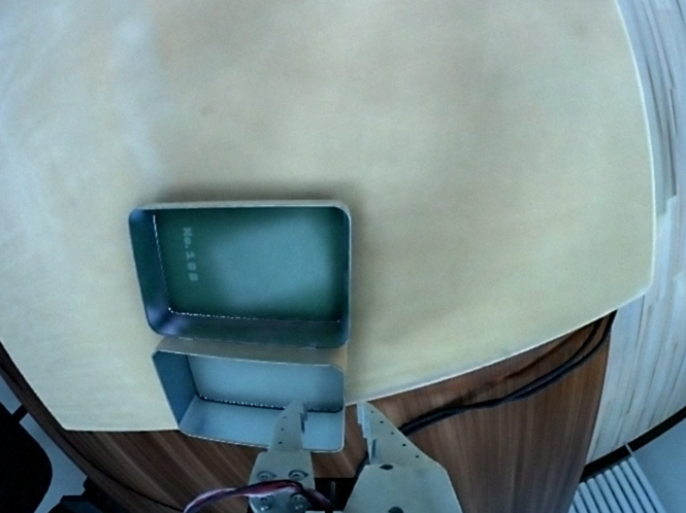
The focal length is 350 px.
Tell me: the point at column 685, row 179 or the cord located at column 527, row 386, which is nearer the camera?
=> the cord located at column 527, row 386
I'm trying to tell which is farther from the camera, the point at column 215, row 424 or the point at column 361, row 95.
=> the point at column 215, row 424
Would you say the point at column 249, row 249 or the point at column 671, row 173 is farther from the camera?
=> the point at column 671, row 173
